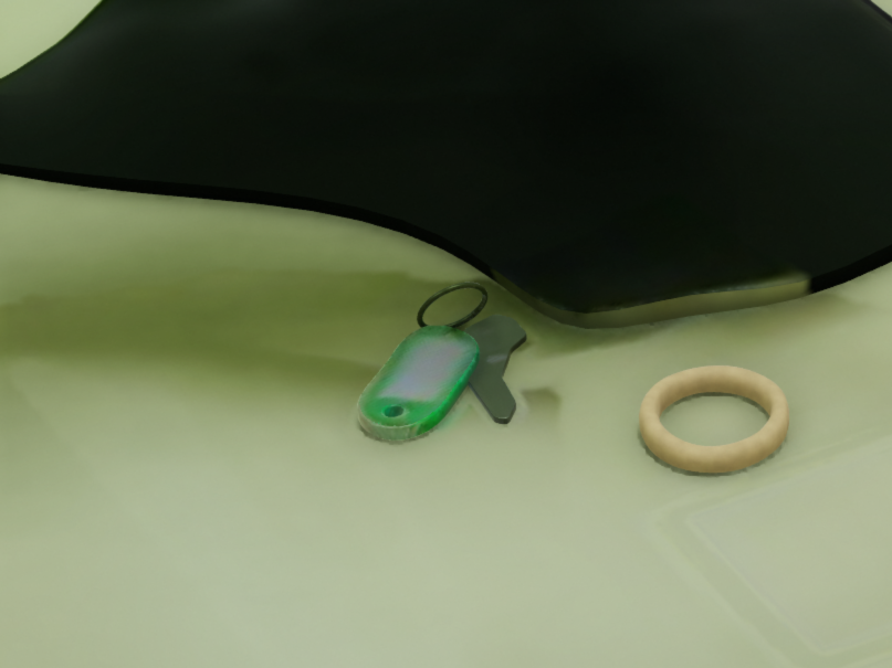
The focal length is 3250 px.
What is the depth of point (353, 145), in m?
0.930
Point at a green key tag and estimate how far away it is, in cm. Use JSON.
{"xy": [427, 367], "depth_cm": 84.2}
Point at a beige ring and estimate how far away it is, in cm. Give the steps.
Pixel: (651, 422)
Opposite edges: (638, 419), (788, 419)
Apparent size = 788 - 638 = 150 px
Real size ≈ 3.7 cm
Distance = focal length · real size / apparent size = 3250 · 3.7 / 150 = 80.2 cm
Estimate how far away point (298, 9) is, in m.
0.982
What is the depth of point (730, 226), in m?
0.874
